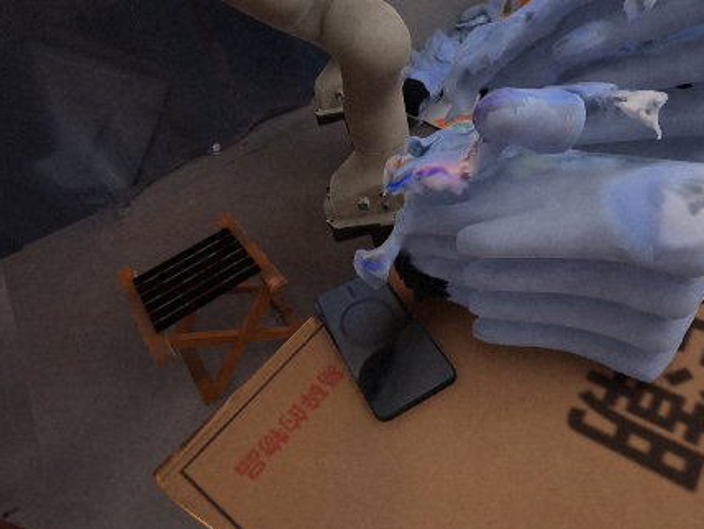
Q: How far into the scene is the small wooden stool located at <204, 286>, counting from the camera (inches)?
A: ~36.4in.
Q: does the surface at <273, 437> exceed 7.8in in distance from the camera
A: Yes.
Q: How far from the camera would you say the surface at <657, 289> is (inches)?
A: ~10.1in.
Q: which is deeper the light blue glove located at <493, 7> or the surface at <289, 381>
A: The light blue glove located at <493, 7>.
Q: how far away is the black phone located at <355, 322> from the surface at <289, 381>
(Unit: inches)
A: ~3.0in.
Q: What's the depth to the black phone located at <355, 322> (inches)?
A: ~16.7in.
